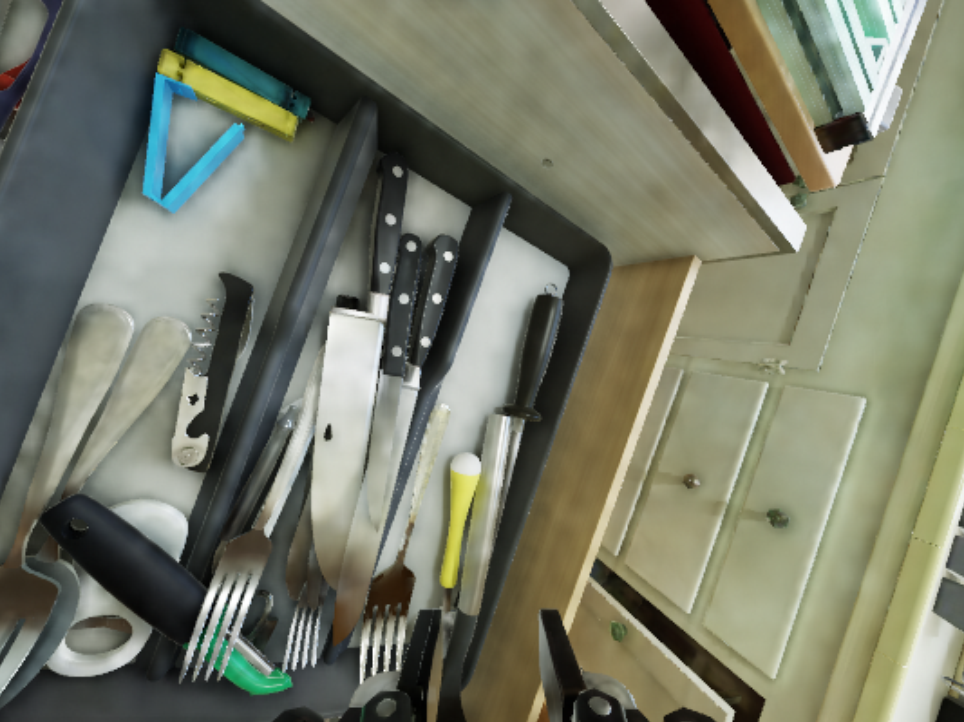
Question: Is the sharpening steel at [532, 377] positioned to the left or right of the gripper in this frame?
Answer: right

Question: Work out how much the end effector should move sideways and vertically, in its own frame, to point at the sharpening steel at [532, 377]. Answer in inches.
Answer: right 1.6 / up 4.1

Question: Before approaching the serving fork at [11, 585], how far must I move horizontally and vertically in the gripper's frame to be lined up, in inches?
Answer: left 9.9 / down 0.5

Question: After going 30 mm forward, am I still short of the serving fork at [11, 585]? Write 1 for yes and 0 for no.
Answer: 1

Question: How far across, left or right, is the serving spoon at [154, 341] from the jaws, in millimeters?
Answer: left 193

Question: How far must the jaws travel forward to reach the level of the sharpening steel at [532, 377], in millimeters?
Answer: 164

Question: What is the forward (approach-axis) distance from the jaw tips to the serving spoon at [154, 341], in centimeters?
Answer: 6.4

